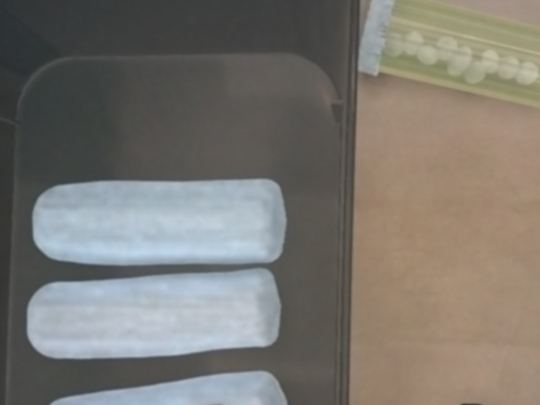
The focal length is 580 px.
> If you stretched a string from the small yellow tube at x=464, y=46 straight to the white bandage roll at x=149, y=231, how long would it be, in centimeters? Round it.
11 centimeters
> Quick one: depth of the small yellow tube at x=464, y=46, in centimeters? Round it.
17 centimeters
